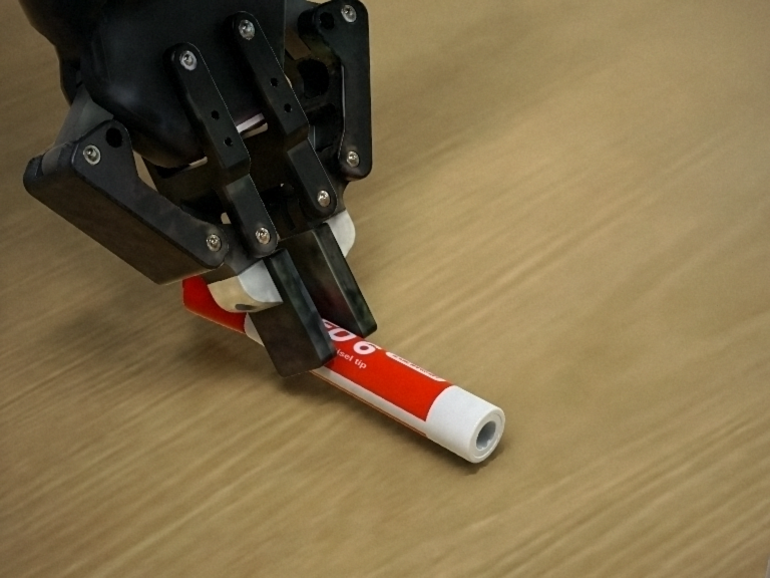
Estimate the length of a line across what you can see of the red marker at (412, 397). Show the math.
Physical size ≈ 5.7 cm
Opposite edges: (334, 357), (498, 441)
Size in pixels = √((498 − 334)² + (441 − 357)²) = 184 px
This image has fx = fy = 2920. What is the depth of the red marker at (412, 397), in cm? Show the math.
Distance = focal length × physical size / size in pixels = 2920 × 5.7 / 184 = 90.5 cm
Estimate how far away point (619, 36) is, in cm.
109.6
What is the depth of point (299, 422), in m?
0.896
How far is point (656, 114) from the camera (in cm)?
105.0
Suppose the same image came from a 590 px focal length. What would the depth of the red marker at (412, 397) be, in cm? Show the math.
Distance = focal length × physical size / size in pixels = 590 × 5.7 / 184 = 18.3 cm
